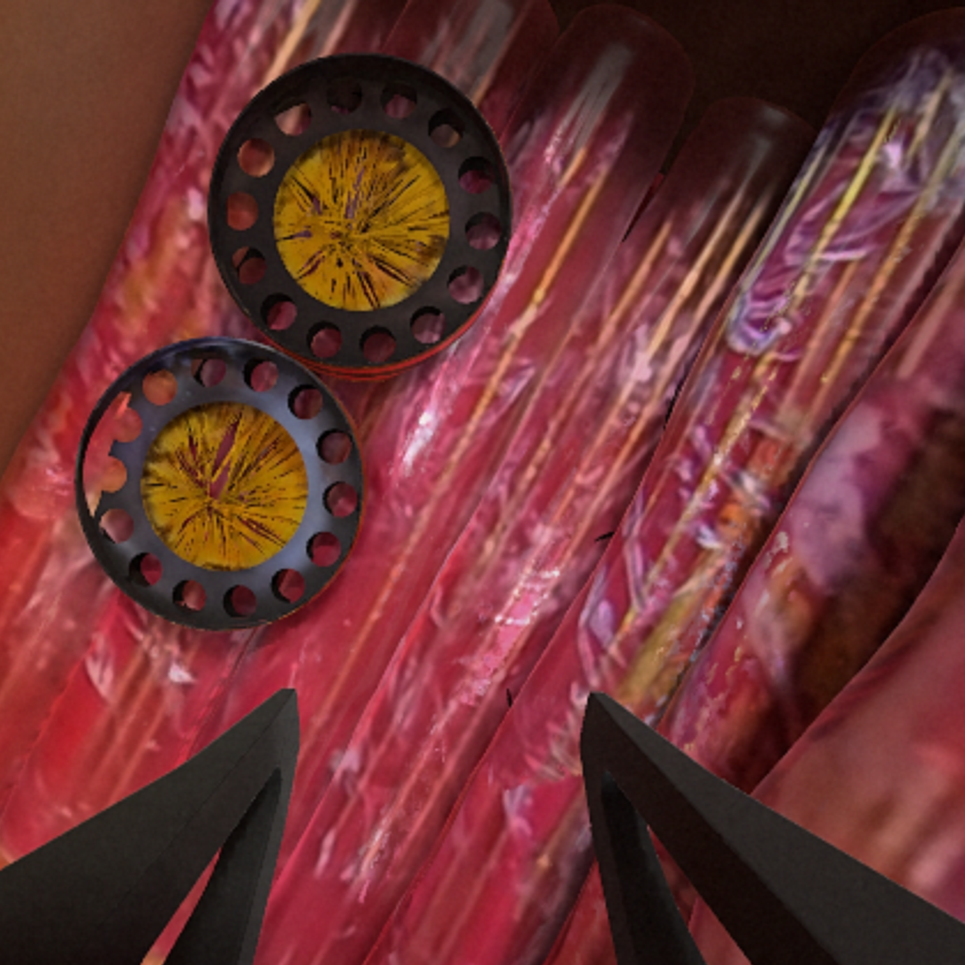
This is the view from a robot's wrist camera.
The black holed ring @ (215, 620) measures one hundred sixty-nine millimetres across.
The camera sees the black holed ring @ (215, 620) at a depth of three hundred forty-one millimetres.
